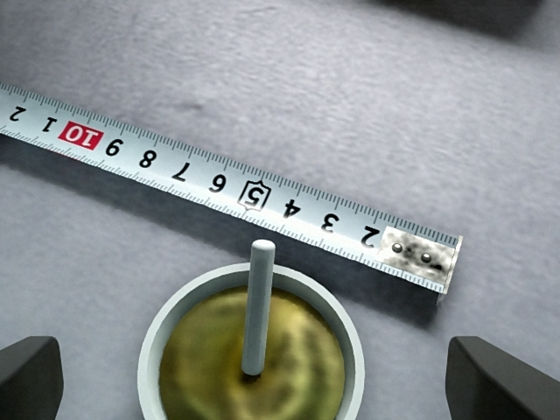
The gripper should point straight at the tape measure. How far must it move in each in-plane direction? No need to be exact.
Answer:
left by 1 centimetre and up by 1 centimetre
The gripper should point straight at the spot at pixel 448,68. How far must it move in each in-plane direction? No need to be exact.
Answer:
right by 5 centimetres and up by 4 centimetres
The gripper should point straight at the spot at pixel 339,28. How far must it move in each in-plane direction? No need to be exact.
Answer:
right by 2 centimetres and up by 5 centimetres
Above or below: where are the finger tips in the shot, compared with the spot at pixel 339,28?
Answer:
below
